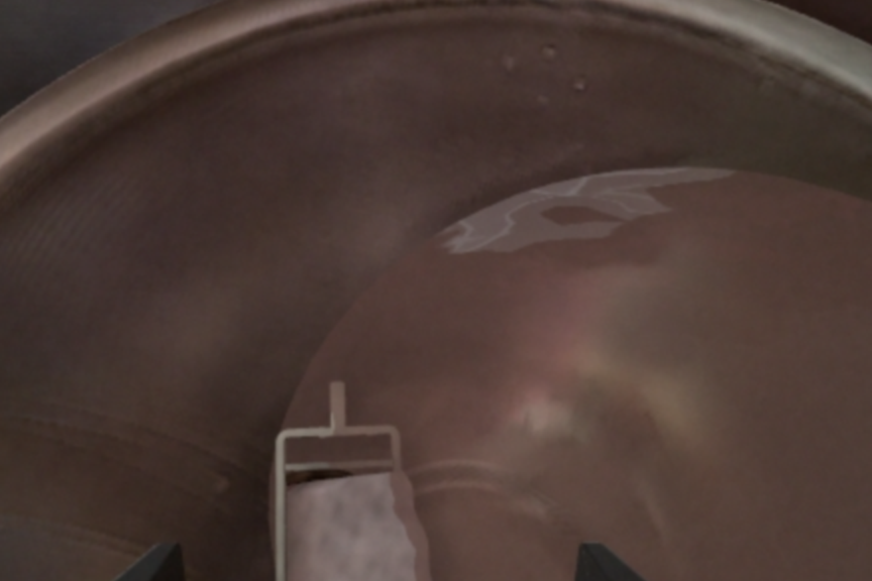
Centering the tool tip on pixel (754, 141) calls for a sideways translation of eight centimetres to the right.
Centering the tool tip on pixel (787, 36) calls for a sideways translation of eight centimetres to the right.
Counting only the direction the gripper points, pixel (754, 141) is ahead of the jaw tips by eight centimetres.
